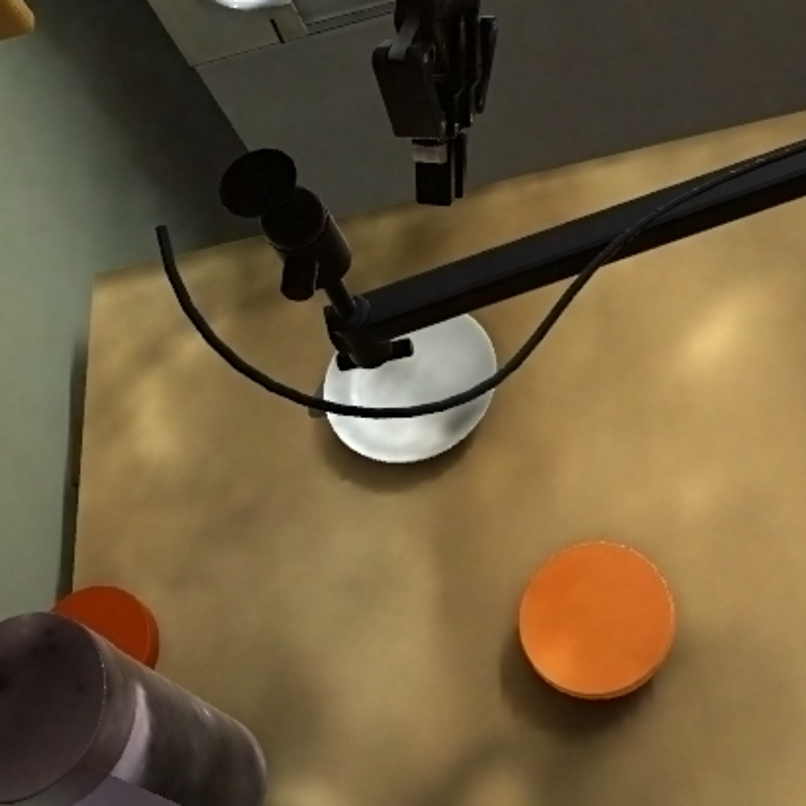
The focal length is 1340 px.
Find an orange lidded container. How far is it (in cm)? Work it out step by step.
Pixel: (622, 630)
Edge pixels: (517, 619), (674, 619)
Apparent size = 674 - 517 = 157 px
Actual size: about 7.8 cm
Distance = focal length * actual size / apparent size = 1340 * 7.8 / 157 = 66.6 cm
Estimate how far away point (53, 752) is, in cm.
53.1
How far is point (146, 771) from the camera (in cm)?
57.4
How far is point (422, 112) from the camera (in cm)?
70.8
